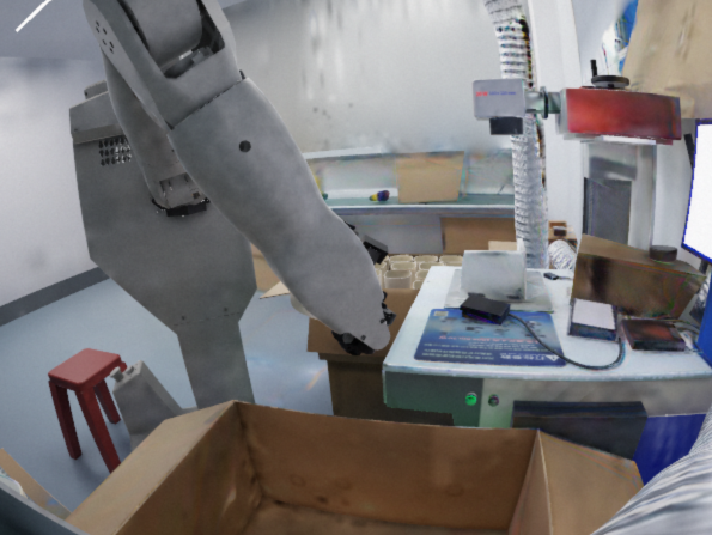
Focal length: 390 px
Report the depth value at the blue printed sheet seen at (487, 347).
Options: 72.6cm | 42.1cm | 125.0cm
72.6cm
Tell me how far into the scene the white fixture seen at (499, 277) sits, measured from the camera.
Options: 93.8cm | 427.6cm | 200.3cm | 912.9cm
93.8cm
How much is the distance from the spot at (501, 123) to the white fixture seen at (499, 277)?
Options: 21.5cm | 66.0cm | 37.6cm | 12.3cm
37.6cm
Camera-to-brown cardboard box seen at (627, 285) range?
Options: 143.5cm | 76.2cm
76.2cm
